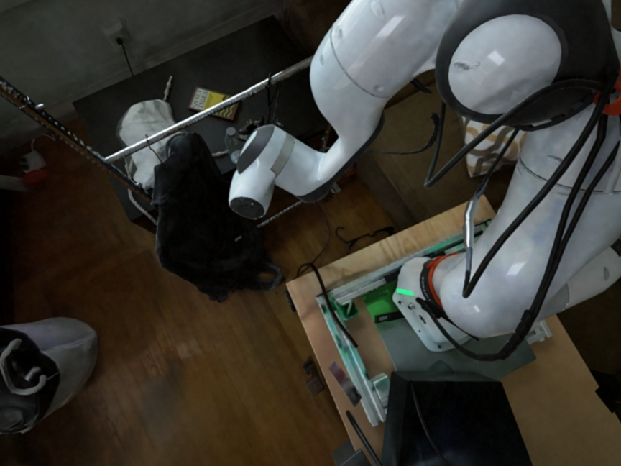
Is it the case that the clothes rack at x=37, y=111 is closer to the camera than the dark jacket at x=195, y=213?
Answer:
yep
What's the camera's distance to the point at x=487, y=224?
Answer:
Around 85.9 cm.
Compute the norm of the vector from the point at x=88, y=150 to the dark jacket at x=195, y=213.
Answer:
Approximately 44.0 cm.
Given the point at x=88, y=150 and the point at x=60, y=193, return the one closer to the camera.
Answer:
The nearer one is the point at x=88, y=150.
40 cm: is the point at x=285, y=166 farther than that from the camera?
Answer:
yep
Say the depth of the point at x=289, y=342.
Answer:
Somewhere near 145.9 cm.
camera distance: the point at x=195, y=180 less than the point at x=468, y=76?
Answer:
nope
